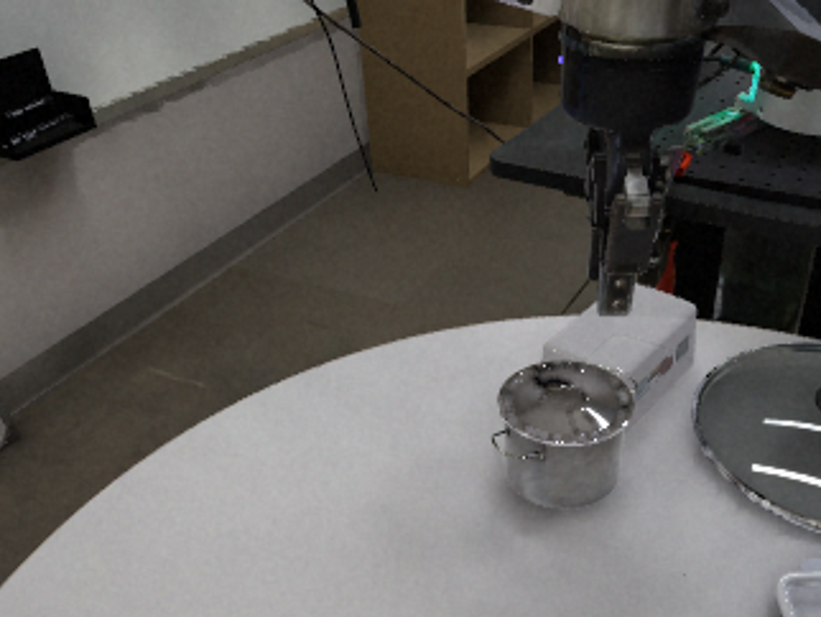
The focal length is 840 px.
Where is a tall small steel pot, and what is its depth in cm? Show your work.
Location: (531, 475)
Opposite edges: (505, 465), (619, 470)
Size in pixels = sqrt((619 - 505)^2 + (470 - 465)^2) = 114 px
Actual size: about 8.4 cm
Depth = focal length * actual size / size in pixels = 840 * 8.4 / 114 = 61.9 cm
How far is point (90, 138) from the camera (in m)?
1.919
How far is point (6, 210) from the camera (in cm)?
177.2
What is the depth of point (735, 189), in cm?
83.1
